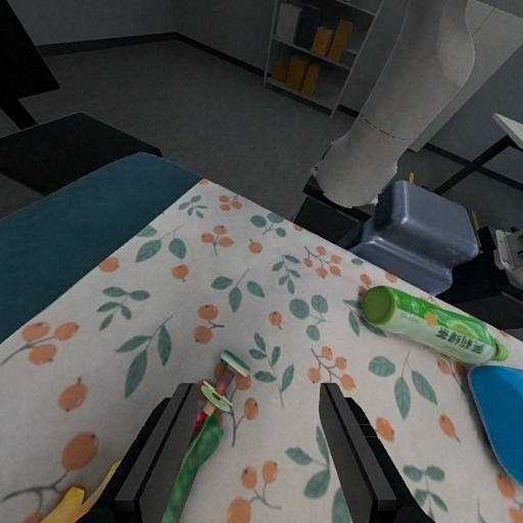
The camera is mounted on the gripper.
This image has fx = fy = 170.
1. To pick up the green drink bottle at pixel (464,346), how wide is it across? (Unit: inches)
Close to 2.3 in.
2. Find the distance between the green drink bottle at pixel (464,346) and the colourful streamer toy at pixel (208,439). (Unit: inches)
It comes to 13.9 in.
